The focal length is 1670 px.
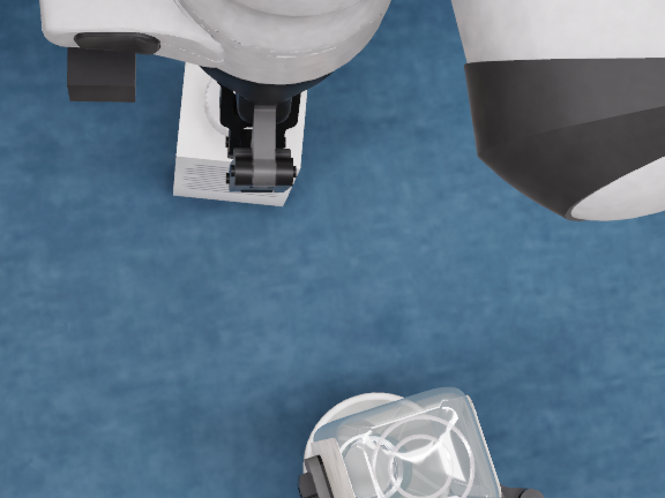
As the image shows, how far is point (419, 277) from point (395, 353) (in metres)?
0.04

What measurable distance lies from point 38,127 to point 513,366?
29.8cm

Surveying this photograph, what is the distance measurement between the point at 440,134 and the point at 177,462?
239mm

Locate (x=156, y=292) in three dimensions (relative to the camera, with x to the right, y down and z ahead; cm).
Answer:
(-9.8, 2.4, 92.7)

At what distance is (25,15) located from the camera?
94.2 cm

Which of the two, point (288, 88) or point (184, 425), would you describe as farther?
point (184, 425)

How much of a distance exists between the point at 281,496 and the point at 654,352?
227 mm

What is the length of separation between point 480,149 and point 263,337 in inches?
16.48

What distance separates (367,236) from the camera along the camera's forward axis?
94.5cm

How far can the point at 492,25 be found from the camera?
0.51 meters

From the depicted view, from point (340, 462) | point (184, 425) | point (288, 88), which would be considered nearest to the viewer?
point (288, 88)

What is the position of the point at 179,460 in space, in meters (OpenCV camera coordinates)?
(-0.084, 0.116, 0.915)

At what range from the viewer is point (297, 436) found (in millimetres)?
924

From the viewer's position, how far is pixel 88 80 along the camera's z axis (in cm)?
61.7

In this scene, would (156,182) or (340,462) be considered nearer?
(340,462)

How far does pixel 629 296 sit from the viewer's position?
95.6cm

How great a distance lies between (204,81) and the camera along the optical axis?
32.89 inches

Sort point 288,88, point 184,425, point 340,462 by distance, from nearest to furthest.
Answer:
1. point 288,88
2. point 340,462
3. point 184,425

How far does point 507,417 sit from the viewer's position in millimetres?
938

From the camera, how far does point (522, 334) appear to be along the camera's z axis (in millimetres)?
946

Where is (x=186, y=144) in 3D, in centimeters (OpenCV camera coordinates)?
(-7.3, -5.2, 83.0)

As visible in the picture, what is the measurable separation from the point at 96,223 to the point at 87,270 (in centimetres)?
2.7
